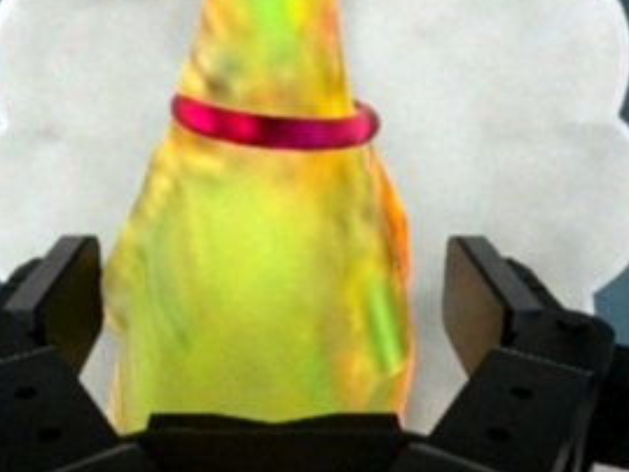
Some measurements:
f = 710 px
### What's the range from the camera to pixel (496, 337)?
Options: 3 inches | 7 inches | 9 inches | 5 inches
5 inches

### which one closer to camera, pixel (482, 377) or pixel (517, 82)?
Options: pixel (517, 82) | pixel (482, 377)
pixel (482, 377)

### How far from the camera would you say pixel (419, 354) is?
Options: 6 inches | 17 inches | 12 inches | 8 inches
8 inches

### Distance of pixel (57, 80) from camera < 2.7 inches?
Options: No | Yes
No

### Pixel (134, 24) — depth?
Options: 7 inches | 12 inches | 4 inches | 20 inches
7 inches

